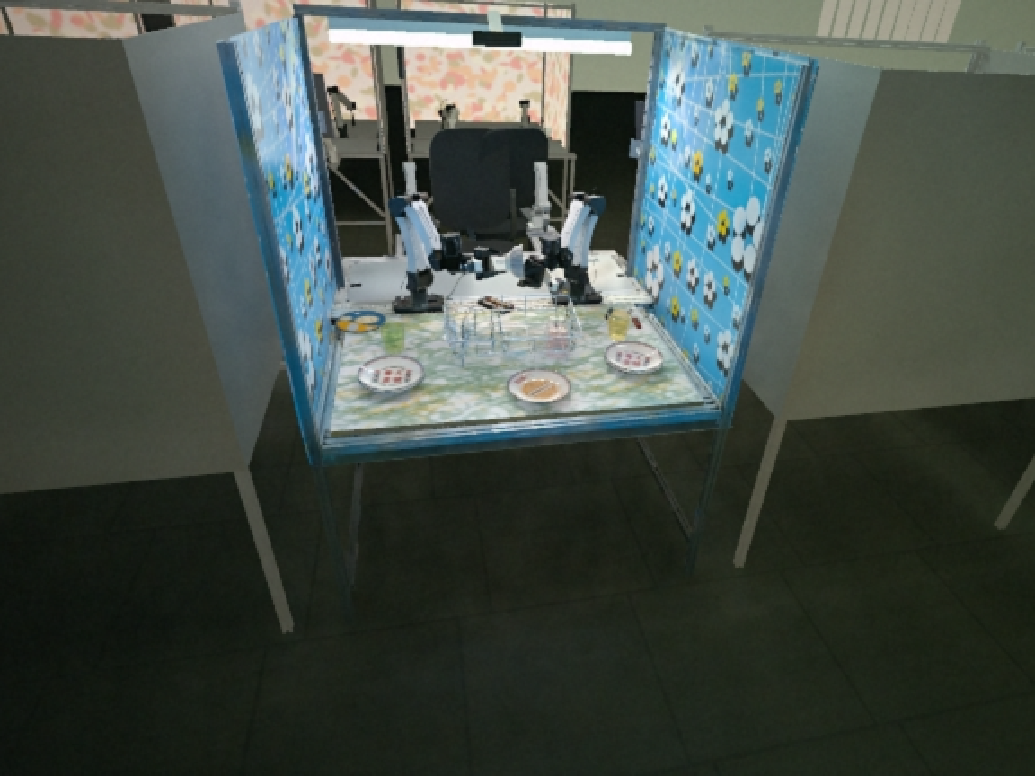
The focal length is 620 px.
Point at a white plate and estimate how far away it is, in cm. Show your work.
Location: (545, 381)
Opposite edges: (507, 386), (571, 386)
Size in the image = 571 - 507 = 64 px
True size ~ 19.7 cm
Distance = focal length * true size / size in the image = 620 * 19.7 / 64 = 190.8 cm
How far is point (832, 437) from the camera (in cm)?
309.9
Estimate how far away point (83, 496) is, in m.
2.487
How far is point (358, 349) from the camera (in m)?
2.076
